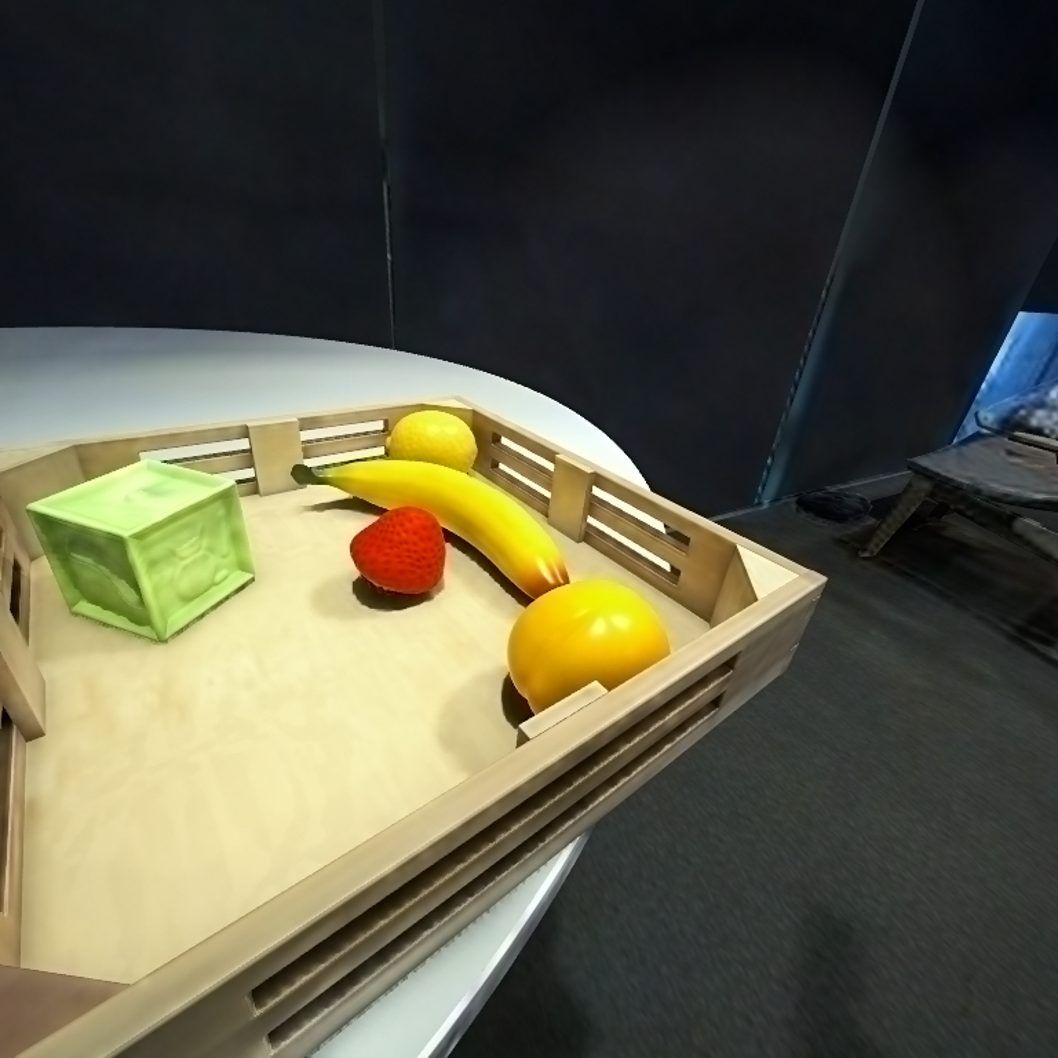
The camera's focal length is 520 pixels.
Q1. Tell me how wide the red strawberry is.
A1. Close to 4.3 centimetres.

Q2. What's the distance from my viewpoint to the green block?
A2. 19.8 centimetres, roughly.

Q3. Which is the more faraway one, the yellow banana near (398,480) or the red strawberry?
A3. The yellow banana.

